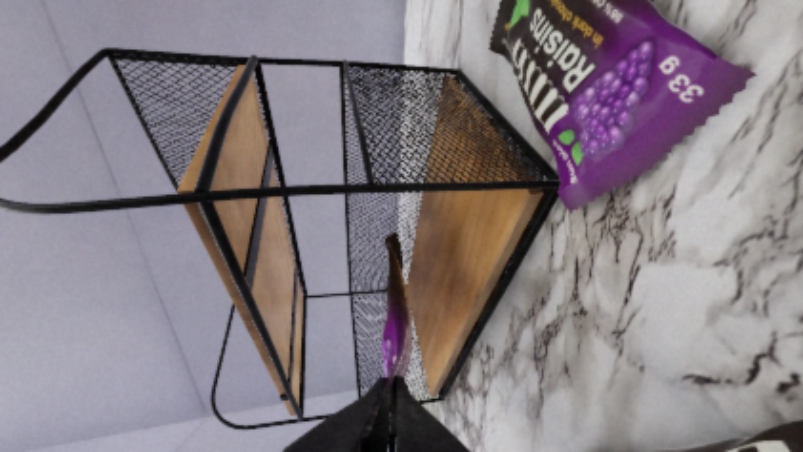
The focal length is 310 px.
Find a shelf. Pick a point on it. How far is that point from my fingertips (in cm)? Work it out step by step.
Where the fingertips would meet: pixel (390, 409), depth: about 15.5 cm
Shelf: pixel (449, 269), depth: about 26.8 cm
Forward = object depth - fingertip depth = 26.8 - 15.5 = 11.3 cm
Right of the fingertips: about 4.4 cm
Down from the fingertips: about -6.3 cm
Straight-line distance = sqrt(forward^2 + right^2 + down^2) = sqrt(11.3^2 + 4.4^2 + (-6.3)^2) = 13.7 cm
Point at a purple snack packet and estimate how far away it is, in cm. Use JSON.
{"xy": [399, 332], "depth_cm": 15.6}
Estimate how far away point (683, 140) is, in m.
0.099
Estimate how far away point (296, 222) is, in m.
0.523
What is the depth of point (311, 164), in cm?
48.6
